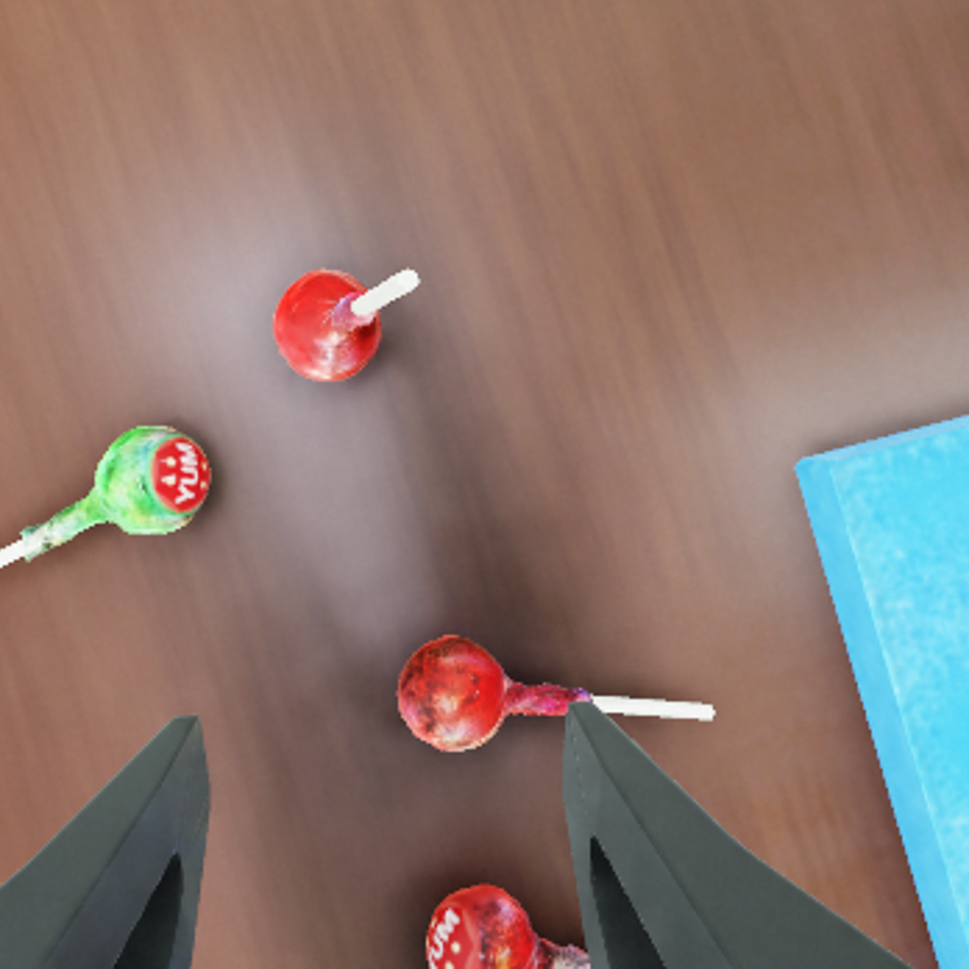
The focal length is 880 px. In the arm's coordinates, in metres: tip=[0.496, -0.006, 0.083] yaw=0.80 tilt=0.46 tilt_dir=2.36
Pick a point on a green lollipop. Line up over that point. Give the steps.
Green lollipop: pixel (176, 471)
Where the gripper would land: (387, 586)
Error right in the image: about -0.047 m
Error up in the image: about 0.031 m
Image right, in the arm's axes = (cos(yaw), sin(yaw)) = (cos(0.80), sin(0.80)) = (0.697, 0.717)
Image up, in the arm's axes = (-sin(yaw), cos(yaw)) = (-0.717, 0.697)
Move = error right * image right + error up * image up = -0.047 * (0.697, 0.717) + 0.031 * (-0.717, 0.697) = (-0.055, -0.012) m
Target = tip + move = (0.496, -0.006) + (-0.055, -0.012) = (0.441, -0.018) m
Length of the move = sqrt((-0.055)^2 + (-0.012)^2) = 0.056 m
Lined up before moving (within 0.02 m)? 0.056 >= 0.02, so no
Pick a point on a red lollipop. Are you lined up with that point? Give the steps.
Red lollipop: pixel (318, 313)
Where the gripper would land: (387, 586)
Error right in the image: about -0.013 m
Error up in the image: about 0.067 m
Image right, in the arm's axes = (cos(yaw), sin(yaw)) = (cos(0.80), sin(0.80)) = (0.697, 0.717)
Image up, in the arm's axes = (-sin(yaw), cos(yaw)) = (-0.717, 0.697)
Move = error right * image right + error up * image up = -0.013 * (0.697, 0.717) + 0.067 * (-0.717, 0.697) = (-0.057, 0.037) m
Target = tip + move = (0.496, -0.006) + (-0.057, 0.037) = (0.439, 0.031) m
Length of the move = sqrt((-0.057)^2 + 0.037^2) = 0.068 m
Lined up (within 0.02 m)? 0.068 >= 0.02, so no
